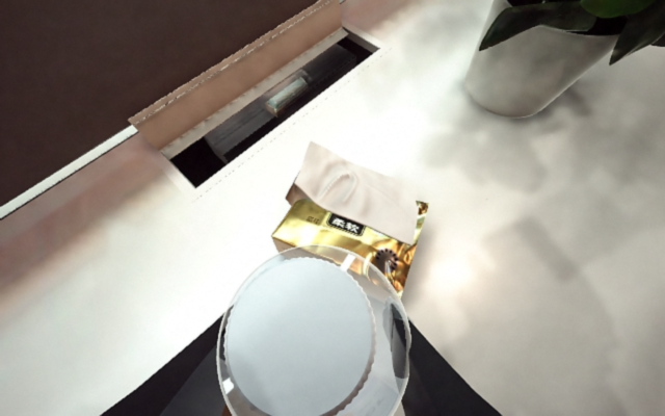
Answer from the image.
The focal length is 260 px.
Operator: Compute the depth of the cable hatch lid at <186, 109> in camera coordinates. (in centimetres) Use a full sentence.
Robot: The range from the camera to the cable hatch lid at <186, 109> is 35.9 centimetres.
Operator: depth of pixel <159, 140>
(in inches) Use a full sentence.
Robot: The z-distance from the camera to pixel <159, 140> is 14.0 inches.
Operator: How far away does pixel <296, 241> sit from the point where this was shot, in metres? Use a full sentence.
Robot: From the lens, pixel <296, 241> is about 0.250 metres away.
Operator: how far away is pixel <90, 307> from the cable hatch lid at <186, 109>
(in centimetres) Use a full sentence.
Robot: The cable hatch lid at <186, 109> and pixel <90, 307> sit about 25.7 centimetres from each other.
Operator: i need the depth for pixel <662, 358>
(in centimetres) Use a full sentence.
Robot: The camera is separated from pixel <662, 358> by 25.6 centimetres.
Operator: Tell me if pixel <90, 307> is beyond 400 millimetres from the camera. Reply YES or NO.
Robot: NO
